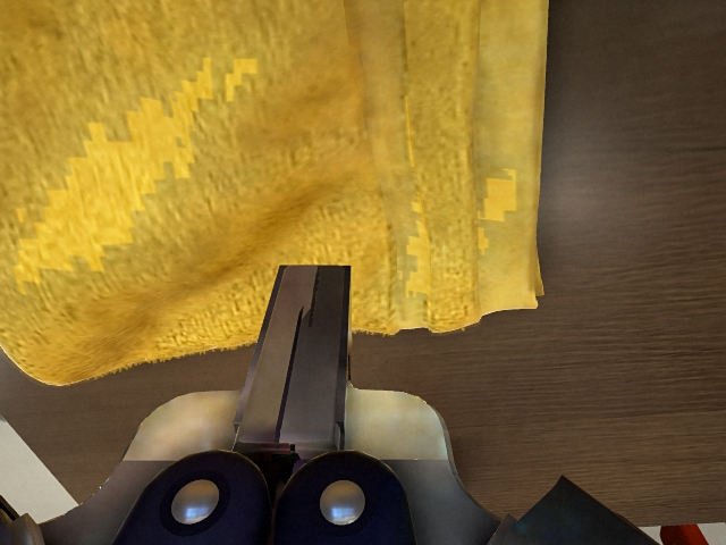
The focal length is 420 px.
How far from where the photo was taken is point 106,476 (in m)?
0.226

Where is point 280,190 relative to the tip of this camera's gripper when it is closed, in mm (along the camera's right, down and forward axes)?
(-14, -29, 32)

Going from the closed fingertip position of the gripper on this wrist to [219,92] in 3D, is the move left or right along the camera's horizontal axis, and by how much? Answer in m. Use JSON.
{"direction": "left", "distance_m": 0.027}

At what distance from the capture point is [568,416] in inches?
7.89

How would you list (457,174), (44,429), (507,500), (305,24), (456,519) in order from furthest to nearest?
(507,500)
(44,429)
(457,174)
(305,24)
(456,519)

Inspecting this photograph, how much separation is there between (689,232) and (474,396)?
0.344 ft

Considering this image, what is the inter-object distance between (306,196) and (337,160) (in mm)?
14

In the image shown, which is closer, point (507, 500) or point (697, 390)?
point (697, 390)

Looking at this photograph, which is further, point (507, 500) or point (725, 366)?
point (507, 500)

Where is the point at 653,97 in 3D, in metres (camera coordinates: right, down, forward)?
(0.085, -0.051, 0.123)

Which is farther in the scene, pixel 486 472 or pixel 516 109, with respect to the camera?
pixel 486 472

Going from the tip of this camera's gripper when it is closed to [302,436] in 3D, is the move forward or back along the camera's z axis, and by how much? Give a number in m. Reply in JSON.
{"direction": "back", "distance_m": 0.037}

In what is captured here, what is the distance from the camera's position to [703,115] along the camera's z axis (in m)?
0.126

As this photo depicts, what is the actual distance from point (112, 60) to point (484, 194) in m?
0.102

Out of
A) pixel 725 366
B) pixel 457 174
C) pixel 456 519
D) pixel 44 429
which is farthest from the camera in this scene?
pixel 44 429

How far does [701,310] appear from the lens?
0.545 ft

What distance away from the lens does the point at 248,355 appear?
179 millimetres

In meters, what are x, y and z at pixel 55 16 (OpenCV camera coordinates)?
(-0.075, -0.062, 0.103)

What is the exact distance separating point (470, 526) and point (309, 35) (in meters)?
0.098

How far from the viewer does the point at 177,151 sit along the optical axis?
11.0cm

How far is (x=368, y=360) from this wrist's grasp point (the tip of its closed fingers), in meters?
0.104

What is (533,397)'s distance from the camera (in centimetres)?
19.3

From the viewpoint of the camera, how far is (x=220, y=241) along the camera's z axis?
117mm

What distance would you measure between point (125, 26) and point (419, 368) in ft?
0.500

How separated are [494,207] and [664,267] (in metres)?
0.084

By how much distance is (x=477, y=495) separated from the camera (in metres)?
0.237

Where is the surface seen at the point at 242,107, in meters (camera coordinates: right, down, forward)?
(-0.029, -0.040, 0.103)
